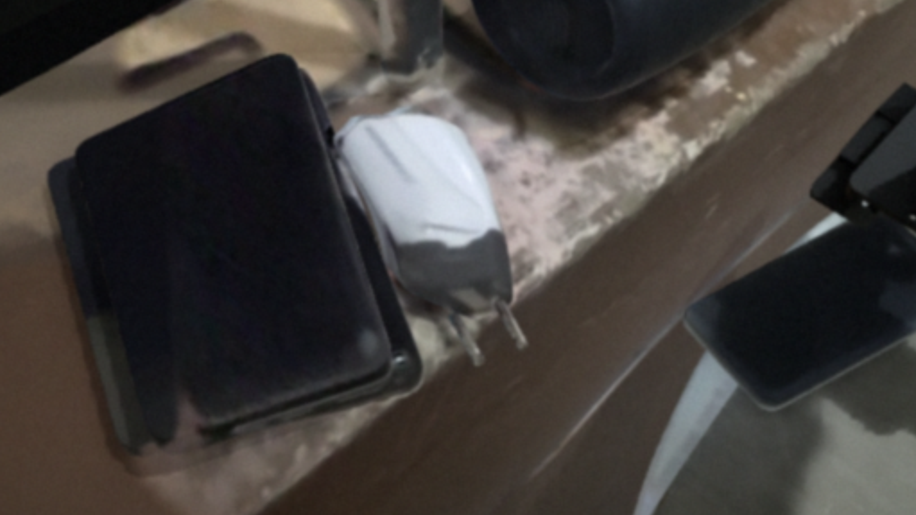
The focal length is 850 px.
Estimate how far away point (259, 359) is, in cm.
28.4
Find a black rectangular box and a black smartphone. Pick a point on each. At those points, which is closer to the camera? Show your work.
Black rectangular box: at (210, 189), depth ≈ 33.2 cm
Black smartphone: at (798, 325), depth ≈ 44.9 cm
Comparison: 33.2 < 44.9
Answer: black rectangular box
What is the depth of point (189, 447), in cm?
27.7
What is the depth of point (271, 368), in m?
0.282
